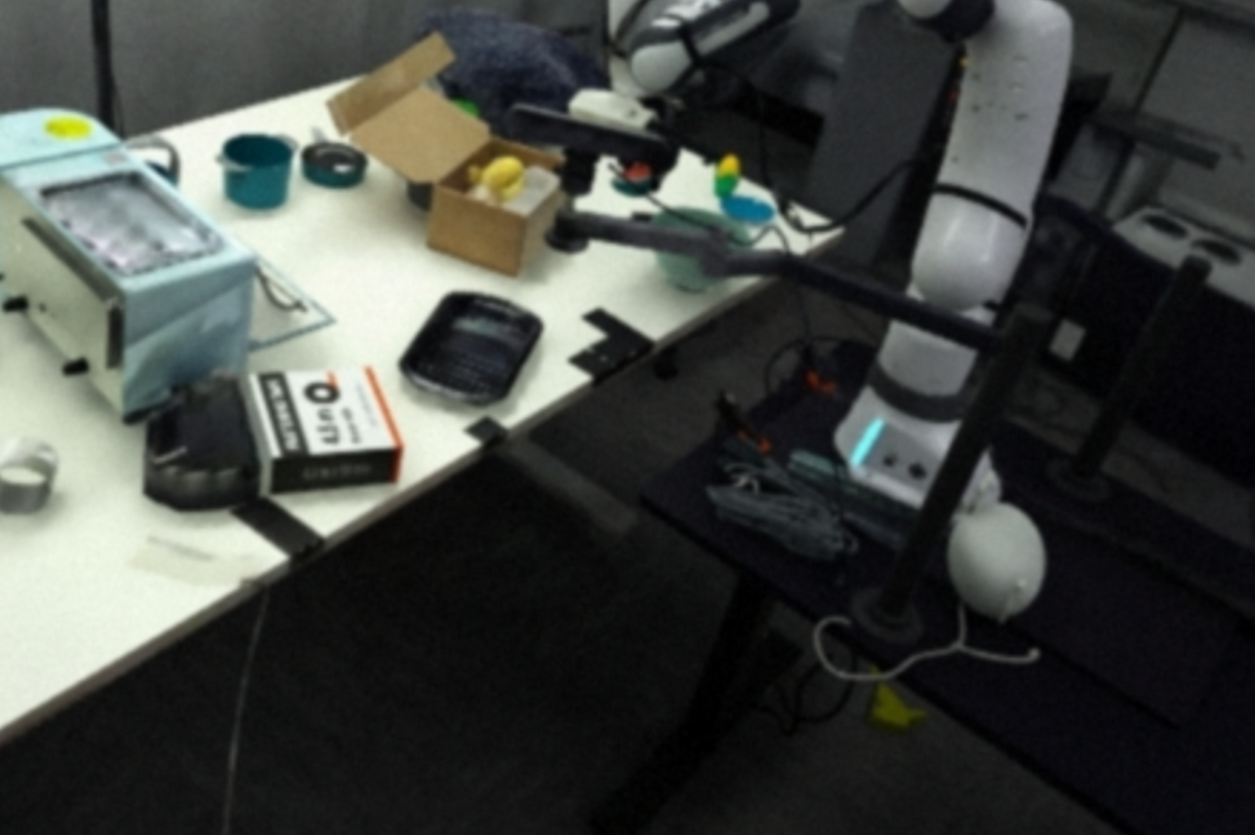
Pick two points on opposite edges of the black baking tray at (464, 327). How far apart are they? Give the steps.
Real span ≈ 15.6 cm
Edge pixels: (423, 324), (520, 373)
Apparent span = √((520 − 423)² + (373 − 324)²) = 109 px
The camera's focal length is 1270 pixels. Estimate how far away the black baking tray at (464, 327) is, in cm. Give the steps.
Distance = focal length × real span / apparent span = 1270 × 15.6 / 109 = 181.8 cm
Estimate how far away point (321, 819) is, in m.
2.001
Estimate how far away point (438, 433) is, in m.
1.618
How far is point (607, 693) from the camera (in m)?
2.301
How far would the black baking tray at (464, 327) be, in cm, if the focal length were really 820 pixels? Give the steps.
Distance = focal length × real span / apparent span = 820 × 15.6 / 109 = 117.4 cm
